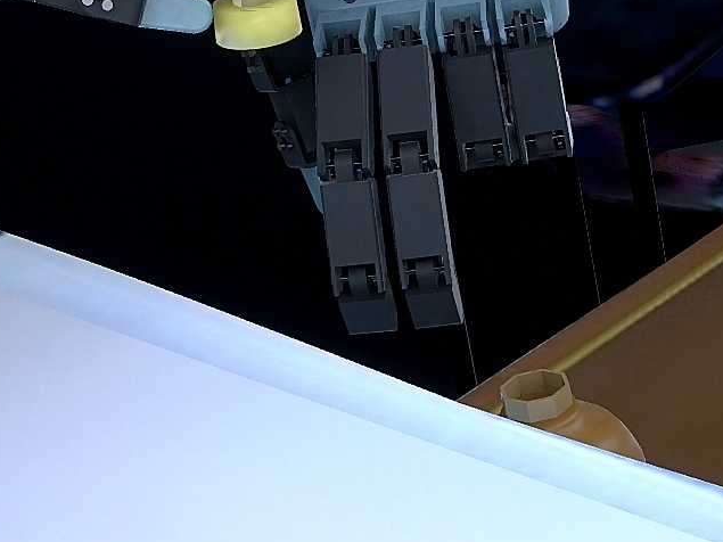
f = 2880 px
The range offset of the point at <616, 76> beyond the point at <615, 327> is 87 cm.
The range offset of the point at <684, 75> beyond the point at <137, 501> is 138 cm.
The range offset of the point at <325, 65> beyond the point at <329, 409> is 31 cm.
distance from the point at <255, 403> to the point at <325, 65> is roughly 32 cm
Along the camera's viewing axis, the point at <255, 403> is 87 cm out.
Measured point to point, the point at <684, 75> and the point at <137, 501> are 143 cm apart.
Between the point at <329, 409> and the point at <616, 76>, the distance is 135 cm.
